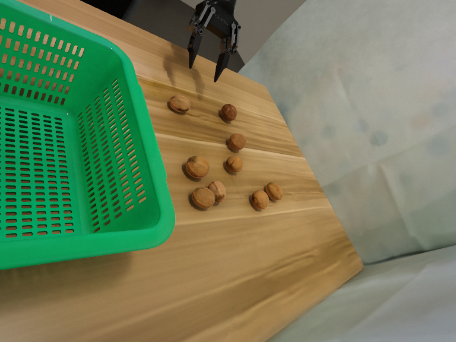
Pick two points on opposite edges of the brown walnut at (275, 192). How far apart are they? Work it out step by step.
Actual span: about 4.0 cm
Opposite edges: (267, 184), (281, 198)
Apparent span = sqrt((281 - 267)^2 + (198 - 184)^2) = 20 px
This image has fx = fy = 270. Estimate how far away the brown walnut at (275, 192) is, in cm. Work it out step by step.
Distance = focal length * actual span / apparent span = 270 * 4.0 / 20 = 54.0 cm
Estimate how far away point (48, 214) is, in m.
0.271
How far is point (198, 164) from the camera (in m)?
0.420
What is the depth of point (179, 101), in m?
0.496
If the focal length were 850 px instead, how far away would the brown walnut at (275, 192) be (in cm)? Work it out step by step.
Distance = focal length * actual span / apparent span = 850 * 4.0 / 20 = 170.0 cm
